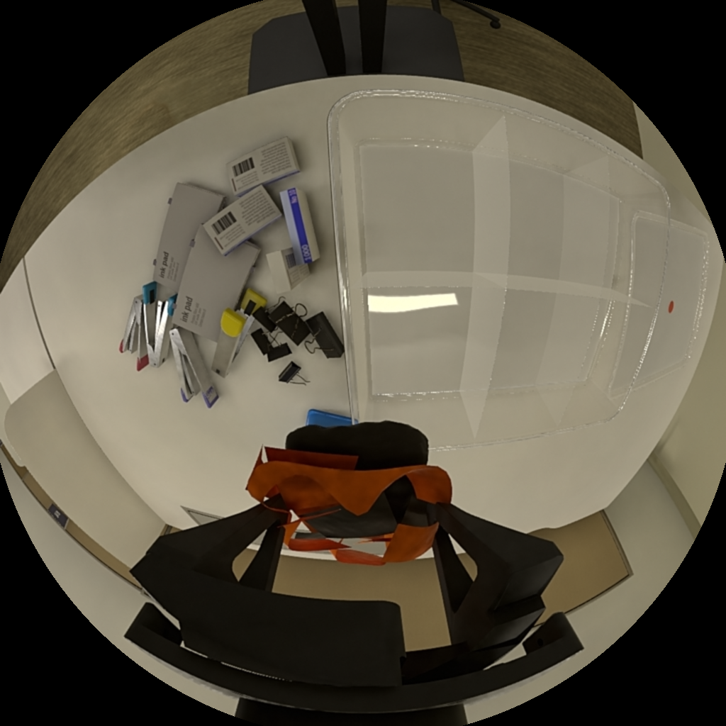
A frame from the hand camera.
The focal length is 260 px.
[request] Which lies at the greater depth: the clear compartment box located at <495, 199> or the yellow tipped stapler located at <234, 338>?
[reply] Of the two, the clear compartment box located at <495, 199> and the yellow tipped stapler located at <234, 338>, the farther is the yellow tipped stapler.
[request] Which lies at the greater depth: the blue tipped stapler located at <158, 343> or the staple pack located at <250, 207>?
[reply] Of the two, the blue tipped stapler located at <158, 343> and the staple pack located at <250, 207>, the farther is the blue tipped stapler.
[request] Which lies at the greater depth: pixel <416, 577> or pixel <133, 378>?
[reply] Of the two, pixel <416, 577> and pixel <133, 378>, the farther is pixel <416, 577>.
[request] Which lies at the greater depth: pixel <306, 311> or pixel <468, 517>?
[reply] Of the two, pixel <306, 311> and pixel <468, 517>, the farther is pixel <306, 311>.
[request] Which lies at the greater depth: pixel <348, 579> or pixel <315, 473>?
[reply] Of the two, pixel <348, 579> and pixel <315, 473>, the farther is pixel <348, 579>.
